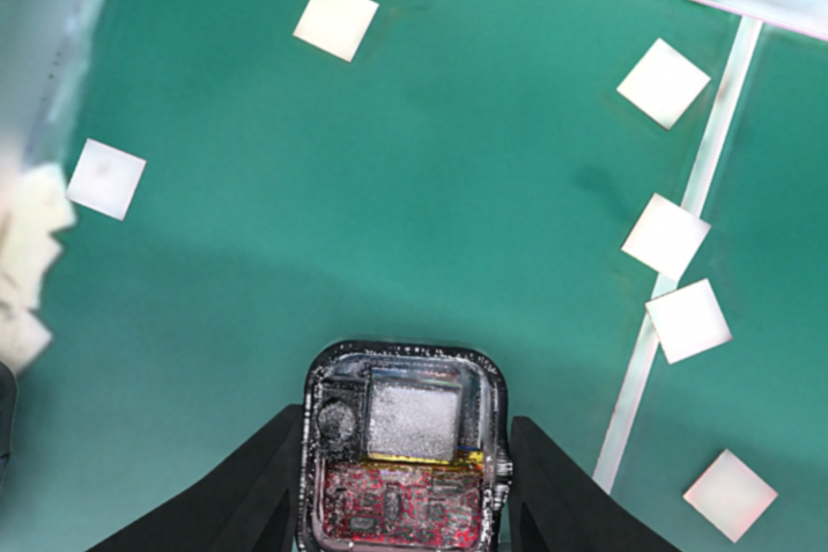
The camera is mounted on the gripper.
Operator: Which vertical way does the arm shift, in its camera's picture, to aim straight at the white square at pixel (103, 191)?
Robot: Up, in its own frame.
Operator: Quick one: lateral offset from the jaws to the white square at pixel (103, 191)?
Robot: That's 7.4 centimeters left.
Operator: Along the tool's pointing axis, how far past the tip is the white square at pixel (103, 191)?
Robot: 4.2 centimeters more.
